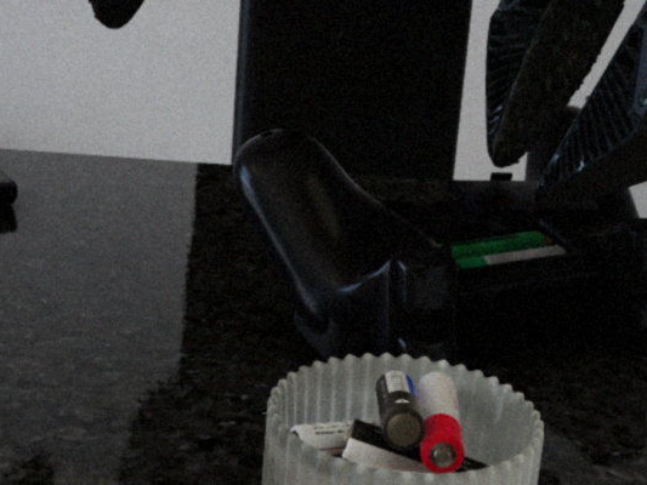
**Question:** Guess how far the spot at (495, 144) is from the lens.
[a] 31.5 inches [b] 50.2 inches [c] 12.4 inches [d] 19.7 inches
**Answer:** [d] 19.7 inches

**Question:** Okay, the spot at (160, 195) versus the spot at (449, 358): which one's closer to the camera?
[a] the spot at (160, 195) [b] the spot at (449, 358)
**Answer:** [b] the spot at (449, 358)

**Question:** I'd like the distance from the camera to the spot at (155, 469).
[a] 16.4 inches [b] 34.6 inches
**Answer:** [a] 16.4 inches

**Question:** Find the depth of the spot at (419, 240).
[a] 19.6 inches [b] 36.9 inches
**Answer:** [a] 19.6 inches

**Question:** From where this photo was taken, how far away is the spot at (315, 102)?
[a] 38.9 inches [b] 60.9 inches
**Answer:** [a] 38.9 inches

**Question:** What's the z-distance of the spot at (12, 463) from the camera?
[a] 16.3 inches [b] 23.2 inches
**Answer:** [a] 16.3 inches

**Question:** distance from the spot at (449, 358) to the spot at (495, 144)?
[a] 6.6 inches [b] 3.0 inches
**Answer:** [b] 3.0 inches

